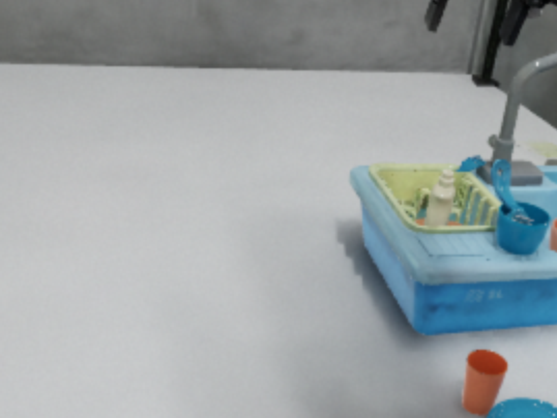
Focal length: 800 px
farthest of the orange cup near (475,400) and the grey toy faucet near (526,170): grey toy faucet
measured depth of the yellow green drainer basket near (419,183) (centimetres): 101.1
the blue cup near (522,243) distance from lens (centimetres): 82.6
